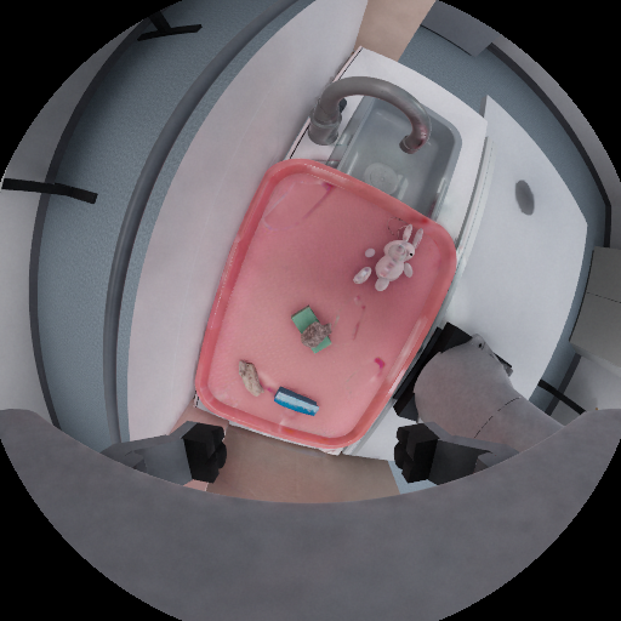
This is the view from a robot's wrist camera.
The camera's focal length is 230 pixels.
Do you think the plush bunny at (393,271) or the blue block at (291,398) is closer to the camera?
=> The plush bunny sits closer.
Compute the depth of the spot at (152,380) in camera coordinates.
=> Roughly 17.9 cm from the viewpoint.
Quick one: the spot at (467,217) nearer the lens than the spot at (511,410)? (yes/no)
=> no
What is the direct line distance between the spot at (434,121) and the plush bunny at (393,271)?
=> About 28.9 cm apart.
